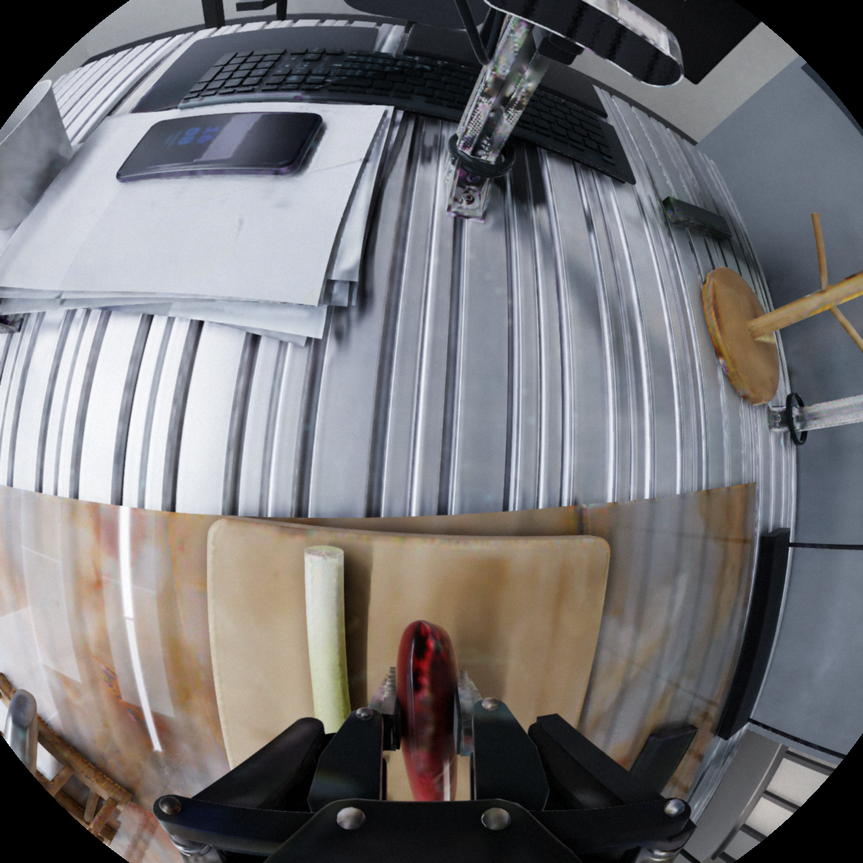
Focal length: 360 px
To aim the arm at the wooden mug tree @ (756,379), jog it 342mm right and 182mm up.
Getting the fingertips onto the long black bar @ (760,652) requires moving 381mm right, 129mm down and 120mm forward.
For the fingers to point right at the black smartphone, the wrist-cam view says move up.
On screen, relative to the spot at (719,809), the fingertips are higher.
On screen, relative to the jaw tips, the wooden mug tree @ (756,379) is higher.
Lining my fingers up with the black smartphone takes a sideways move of 154mm left.
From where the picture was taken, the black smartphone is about 178mm away.
